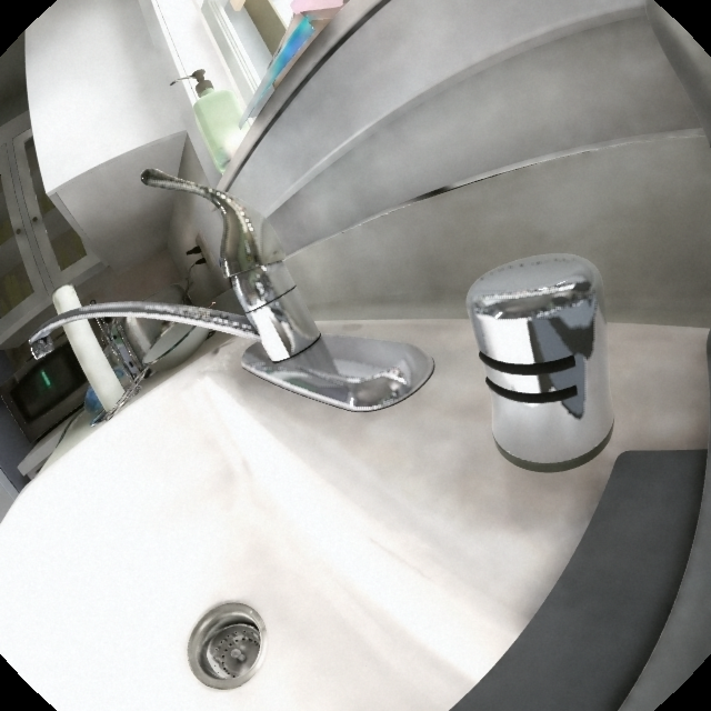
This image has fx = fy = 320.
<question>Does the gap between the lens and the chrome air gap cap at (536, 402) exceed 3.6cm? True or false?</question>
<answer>True</answer>
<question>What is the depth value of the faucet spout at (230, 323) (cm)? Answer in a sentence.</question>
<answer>The z-distance from the camera to the faucet spout at (230, 323) is 22.8cm.</answer>
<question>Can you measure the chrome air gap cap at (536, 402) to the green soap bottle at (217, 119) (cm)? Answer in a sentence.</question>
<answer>In the real scene, the chrome air gap cap at (536, 402) and the green soap bottle at (217, 119) are separated by 50.4cm, point to point.</answer>
